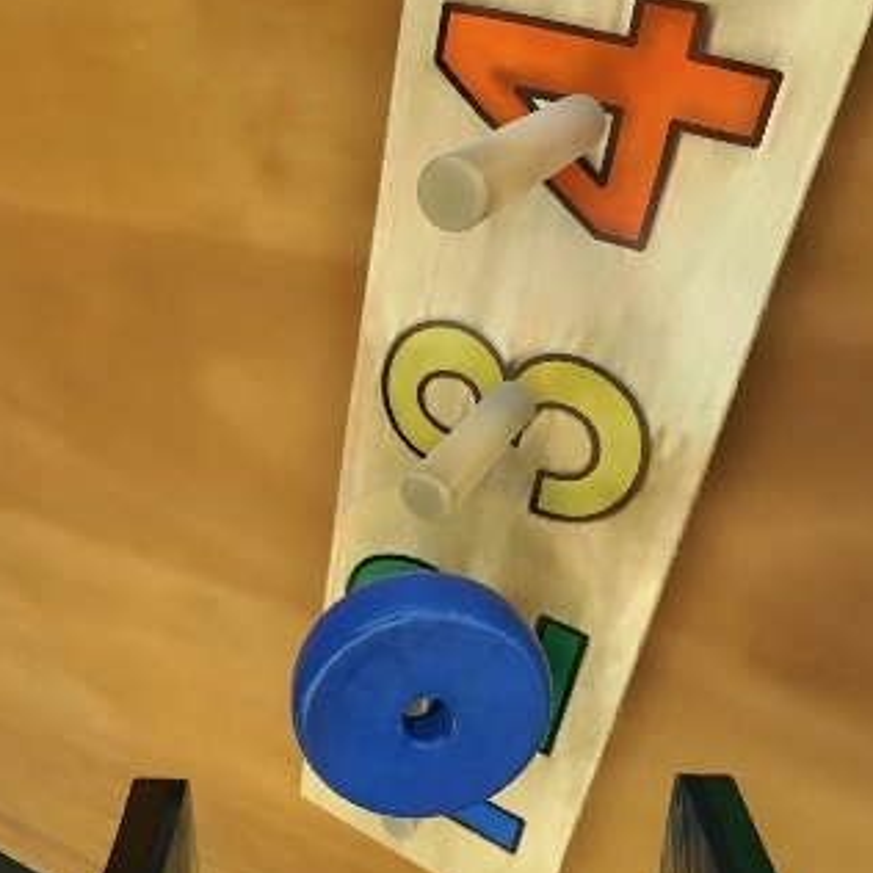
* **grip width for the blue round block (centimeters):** 3.8
